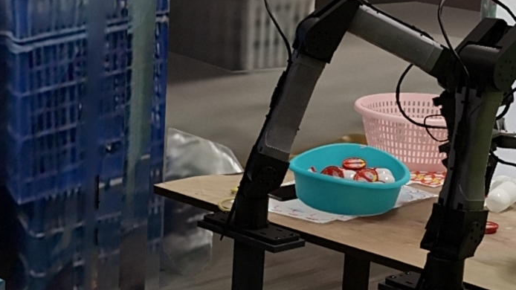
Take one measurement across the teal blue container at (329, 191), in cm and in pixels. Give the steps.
True size ≈ 22.6 cm
Edge pixels: (294, 179), (409, 179)
Size in the image = 409 - 294 = 115 px
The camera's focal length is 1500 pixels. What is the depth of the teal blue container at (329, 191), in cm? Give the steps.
Distance from the camera = focal length * true size / size in the image = 1500 * 22.6 / 115 = 294.8 cm
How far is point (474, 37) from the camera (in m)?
2.414
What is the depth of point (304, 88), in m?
2.723
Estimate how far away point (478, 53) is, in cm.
238.0
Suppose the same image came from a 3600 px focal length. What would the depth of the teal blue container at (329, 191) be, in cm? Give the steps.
Distance from the camera = focal length * true size / size in the image = 3600 * 22.6 / 115 = 707.5 cm
